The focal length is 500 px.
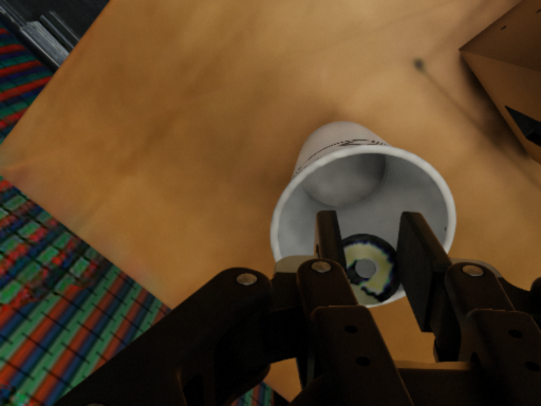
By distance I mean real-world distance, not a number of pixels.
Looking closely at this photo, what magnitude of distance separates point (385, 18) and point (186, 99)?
117 millimetres

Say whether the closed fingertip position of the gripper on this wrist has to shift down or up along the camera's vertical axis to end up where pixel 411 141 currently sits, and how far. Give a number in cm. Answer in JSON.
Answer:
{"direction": "up", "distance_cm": 4.7}

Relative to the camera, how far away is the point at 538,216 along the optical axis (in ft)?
0.99

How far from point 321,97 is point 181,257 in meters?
0.13

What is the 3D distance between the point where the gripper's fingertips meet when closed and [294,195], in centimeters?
10.0

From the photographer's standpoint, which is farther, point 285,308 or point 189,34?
point 189,34

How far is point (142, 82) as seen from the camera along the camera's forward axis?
28.3cm

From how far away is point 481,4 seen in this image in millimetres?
260

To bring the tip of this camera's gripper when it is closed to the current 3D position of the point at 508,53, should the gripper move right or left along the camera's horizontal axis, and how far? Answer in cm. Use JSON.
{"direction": "right", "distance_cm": 6.9}

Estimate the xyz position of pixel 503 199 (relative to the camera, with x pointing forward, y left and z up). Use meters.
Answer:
(0.299, -0.139, 0.002)

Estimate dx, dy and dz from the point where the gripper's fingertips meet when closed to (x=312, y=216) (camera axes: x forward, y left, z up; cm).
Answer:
(10.7, 0.9, 0.4)

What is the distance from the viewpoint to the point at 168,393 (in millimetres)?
84

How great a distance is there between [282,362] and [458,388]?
0.894 ft

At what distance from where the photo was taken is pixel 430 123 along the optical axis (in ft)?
0.93

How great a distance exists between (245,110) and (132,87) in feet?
0.21

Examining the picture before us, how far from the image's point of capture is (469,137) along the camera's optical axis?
286 millimetres

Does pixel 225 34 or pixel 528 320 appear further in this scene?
pixel 225 34

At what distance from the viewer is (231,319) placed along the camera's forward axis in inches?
4.25

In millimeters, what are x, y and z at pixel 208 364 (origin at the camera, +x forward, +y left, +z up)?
(103, 13, -33)

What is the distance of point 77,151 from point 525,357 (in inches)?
10.69

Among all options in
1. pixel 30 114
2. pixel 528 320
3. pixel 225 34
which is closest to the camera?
pixel 528 320

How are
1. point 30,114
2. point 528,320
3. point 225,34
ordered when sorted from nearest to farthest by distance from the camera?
point 528,320
point 225,34
point 30,114

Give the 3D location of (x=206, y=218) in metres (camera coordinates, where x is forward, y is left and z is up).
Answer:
(0.312, 0.040, -0.010)

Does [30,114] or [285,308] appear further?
[30,114]

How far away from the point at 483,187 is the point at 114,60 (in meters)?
0.23

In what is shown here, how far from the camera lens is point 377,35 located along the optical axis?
0.880 feet

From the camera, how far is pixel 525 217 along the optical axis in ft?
0.99
